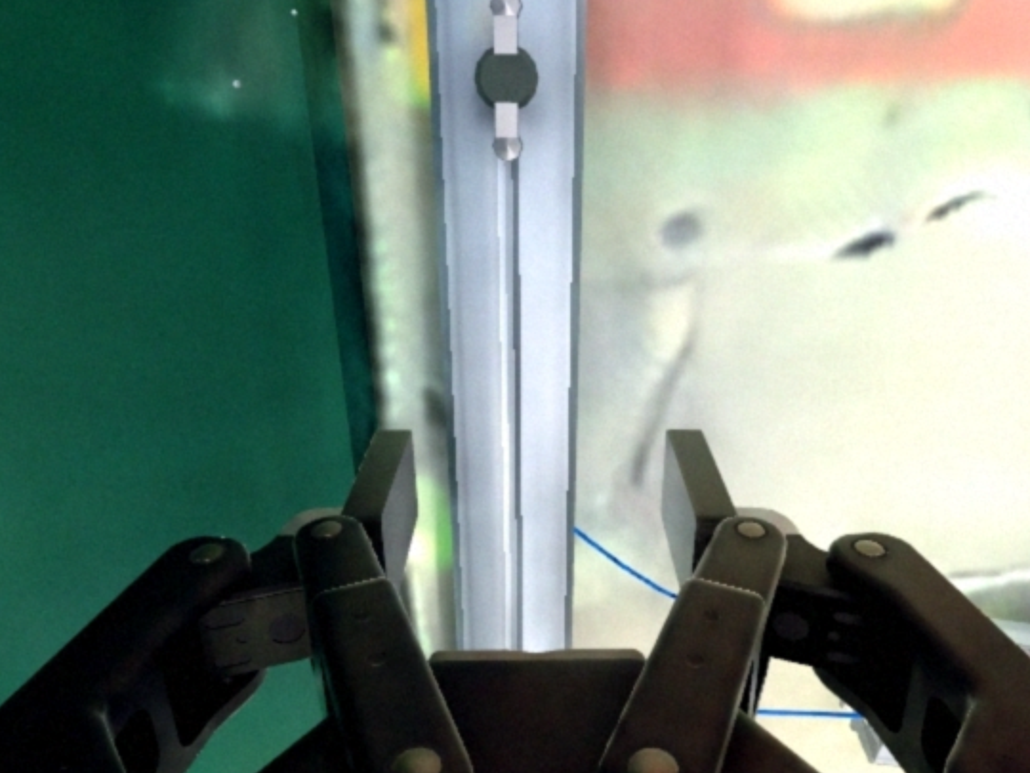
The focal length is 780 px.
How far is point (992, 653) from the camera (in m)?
0.104
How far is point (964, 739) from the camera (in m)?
0.091
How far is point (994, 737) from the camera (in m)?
0.091
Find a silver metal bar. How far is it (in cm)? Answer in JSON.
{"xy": [494, 149], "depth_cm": 14.8}
